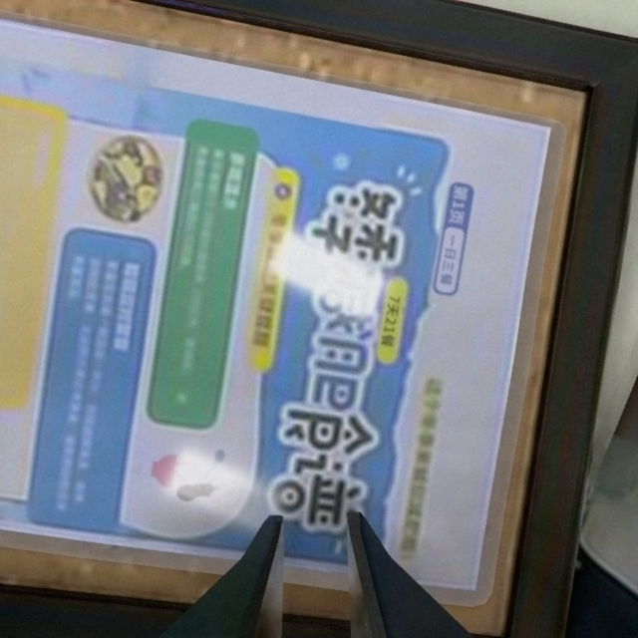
**Question:** The spot at <615, 273> and the spot at <615, 337>: distance, in centimeters? Return JSON.
**Answer:** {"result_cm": 3.5}

**Question:** Let me know the depth of the spot at <42, 73>. Measure in centimeters. Return JSON.
**Answer:** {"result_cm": 17.8}

**Question:** The spot at <318, 33> from the spot at <42, 73>, distance, in centimeters? Return JSON.
**Answer:** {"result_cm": 11.4}

**Question:** Where along the depth axis is the spot at <615, 337>, counting from the camera, in centimeters? Return JSON.
**Answer:** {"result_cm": 20.9}

**Question:** Let me know the depth of the spot at <318, 33>. Measure in centimeters. Return JSON.
**Answer:** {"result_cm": 18.3}

**Question:** Can you estimate how far the spot at <525, 613> is from the spot at <364, 336>, in centimeters? Return JSON.
**Answer:** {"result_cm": 14.1}

